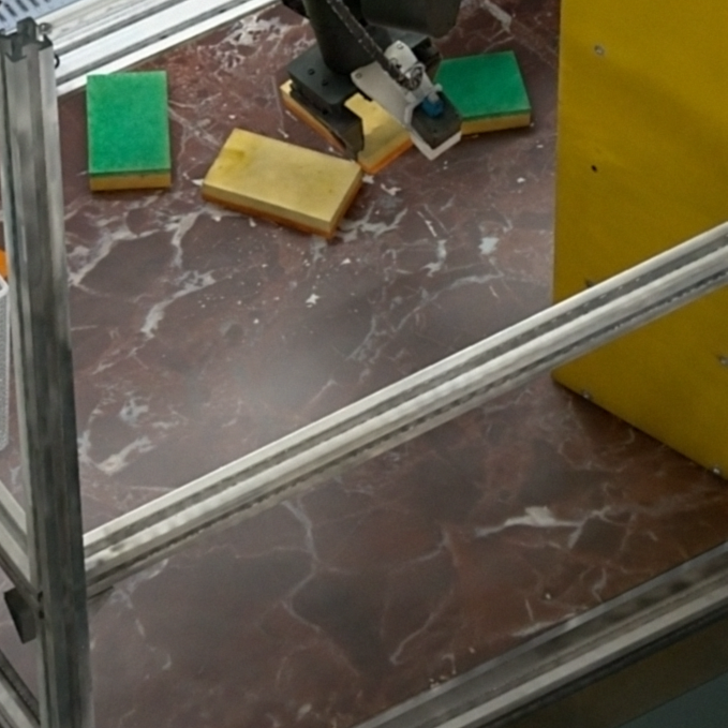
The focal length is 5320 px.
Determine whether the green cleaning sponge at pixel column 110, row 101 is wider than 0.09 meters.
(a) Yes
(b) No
b

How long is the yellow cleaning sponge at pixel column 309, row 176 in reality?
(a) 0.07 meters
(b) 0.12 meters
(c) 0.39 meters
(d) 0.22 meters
b

